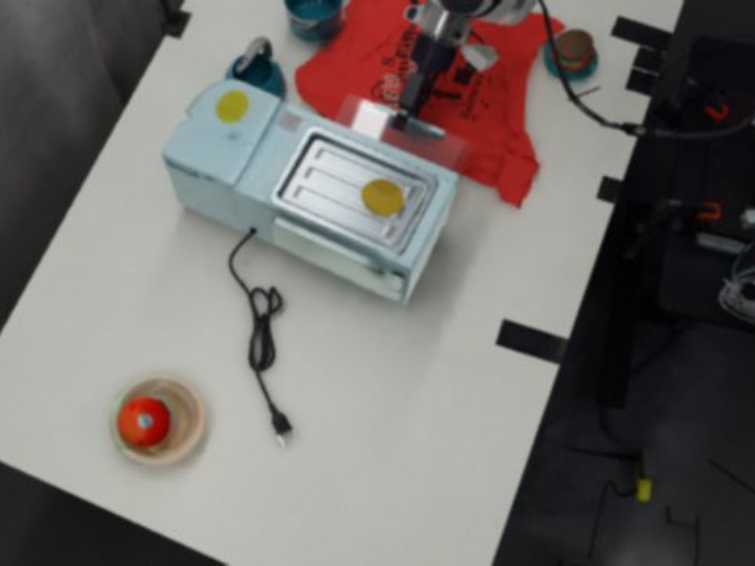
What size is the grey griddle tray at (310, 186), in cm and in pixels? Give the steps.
Real size ≈ 23.0 cm
Opposite edges: (289, 160), (421, 219)
Size in pixels = √((421 - 289)² + (219 - 160)²) = 145 px
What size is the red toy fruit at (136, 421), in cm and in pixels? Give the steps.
Real size ≈ 8.3 cm
Opposite edges: (117, 421), (169, 421)
Size in pixels = 169 - 117 = 52 px
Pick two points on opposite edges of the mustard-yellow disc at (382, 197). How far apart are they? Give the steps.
Real size ≈ 6.8 cm
Opposite edges: (368, 182), (397, 212)
Size in pixels = √((397 - 368)² + (212 - 182)²) = 42 px
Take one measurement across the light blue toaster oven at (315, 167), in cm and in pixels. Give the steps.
Real size ≈ 46.1 cm
Opposite edges: (186, 108), (443, 227)
Size in pixels = √((443 - 186)² + (227 - 108)²) = 283 px
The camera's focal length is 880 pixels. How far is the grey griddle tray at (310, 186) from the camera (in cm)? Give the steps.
Distance = focal length × real size / size in pixels = 880 × 23.0 / 145 = 139.6 cm
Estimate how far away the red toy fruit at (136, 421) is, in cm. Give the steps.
Distance = focal length × real size / size in pixels = 880 × 8.3 / 52 = 140.5 cm
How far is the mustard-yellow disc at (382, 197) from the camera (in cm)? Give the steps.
Distance = focal length × real size / size in pixels = 880 × 6.8 / 42 = 142.5 cm
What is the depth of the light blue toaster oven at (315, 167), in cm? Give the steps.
Distance = focal length × real size / size in pixels = 880 × 46.1 / 283 = 143.3 cm
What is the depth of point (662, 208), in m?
1.557
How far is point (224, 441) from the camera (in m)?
1.464
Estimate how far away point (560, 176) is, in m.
1.594
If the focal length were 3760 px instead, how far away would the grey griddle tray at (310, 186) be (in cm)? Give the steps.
Distance = focal length × real size / size in pixels = 3760 × 23.0 / 145 = 596.4 cm
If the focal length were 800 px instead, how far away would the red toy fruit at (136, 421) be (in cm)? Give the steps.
Distance = focal length × real size / size in pixels = 800 × 8.3 / 52 = 127.7 cm
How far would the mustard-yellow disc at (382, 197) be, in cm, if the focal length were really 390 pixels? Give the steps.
Distance = focal length × real size / size in pixels = 390 × 6.8 / 42 = 63.1 cm
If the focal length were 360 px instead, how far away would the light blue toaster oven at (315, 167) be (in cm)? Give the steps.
Distance = focal length × real size / size in pixels = 360 × 46.1 / 283 = 58.6 cm
